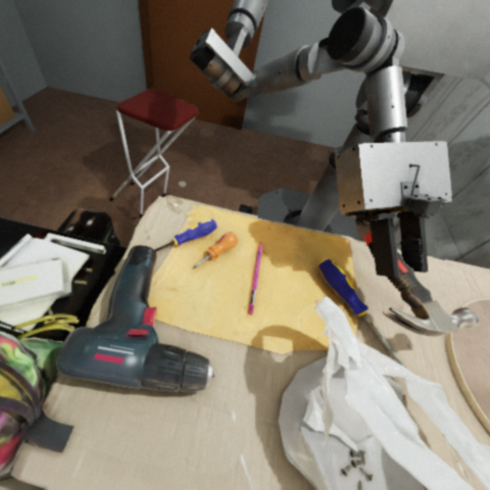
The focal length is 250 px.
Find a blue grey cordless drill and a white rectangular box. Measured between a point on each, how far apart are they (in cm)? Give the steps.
Blue grey cordless drill: pixel (126, 332), depth: about 30.4 cm
White rectangular box: pixel (30, 284), depth: about 47.2 cm
Offset in the image plane: about 24.7 cm
Depth offset = 47.2 - 30.4 = 16.8 cm
Straight-line distance = sqrt(offset in the image plane^2 + depth offset^2) = sqrt(24.7^2 + 16.8^2) = 29.9 cm
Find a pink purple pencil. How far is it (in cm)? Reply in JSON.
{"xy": [259, 256], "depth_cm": 43.8}
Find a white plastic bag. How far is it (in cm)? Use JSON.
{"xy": [342, 402], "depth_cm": 31.9}
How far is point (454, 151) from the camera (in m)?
1.297
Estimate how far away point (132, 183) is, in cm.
172.9
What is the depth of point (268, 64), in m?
0.438
